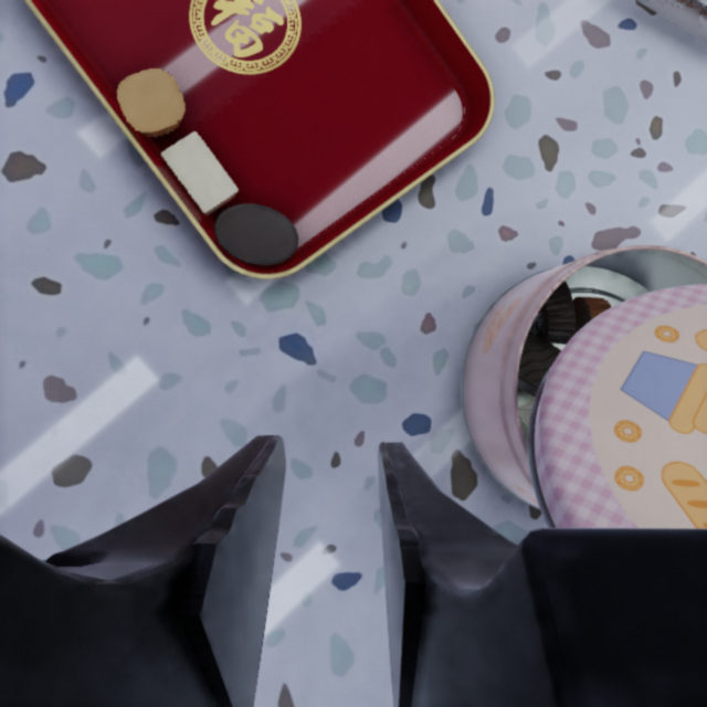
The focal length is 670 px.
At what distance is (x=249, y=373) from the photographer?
0.34m

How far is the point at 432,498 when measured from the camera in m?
0.10

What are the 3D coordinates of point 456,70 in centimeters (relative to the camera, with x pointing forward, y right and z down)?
(35.2, 5.4, -14.9)

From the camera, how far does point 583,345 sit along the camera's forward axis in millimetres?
212

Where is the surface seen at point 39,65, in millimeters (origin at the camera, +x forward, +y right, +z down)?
(324, -152, -139)

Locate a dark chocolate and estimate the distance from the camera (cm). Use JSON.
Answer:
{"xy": [255, 240], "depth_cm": 32.2}

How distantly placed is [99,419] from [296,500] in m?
0.10

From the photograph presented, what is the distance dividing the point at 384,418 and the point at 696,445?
180 mm

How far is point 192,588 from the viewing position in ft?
0.26

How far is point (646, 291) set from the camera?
0.37m

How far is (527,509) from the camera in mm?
357

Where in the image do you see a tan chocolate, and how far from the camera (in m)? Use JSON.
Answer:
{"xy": [157, 94], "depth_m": 0.310}

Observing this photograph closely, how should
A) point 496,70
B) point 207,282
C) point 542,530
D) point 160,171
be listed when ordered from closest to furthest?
point 542,530 → point 160,171 → point 207,282 → point 496,70

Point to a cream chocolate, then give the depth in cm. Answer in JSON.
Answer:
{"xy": [204, 193], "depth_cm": 32.1}

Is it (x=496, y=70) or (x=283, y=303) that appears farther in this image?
(x=496, y=70)

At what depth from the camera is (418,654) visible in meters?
0.09

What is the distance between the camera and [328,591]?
0.34 meters

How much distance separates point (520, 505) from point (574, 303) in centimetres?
11.1

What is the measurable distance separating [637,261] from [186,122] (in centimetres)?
23.6

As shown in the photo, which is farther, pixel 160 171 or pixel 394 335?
pixel 394 335
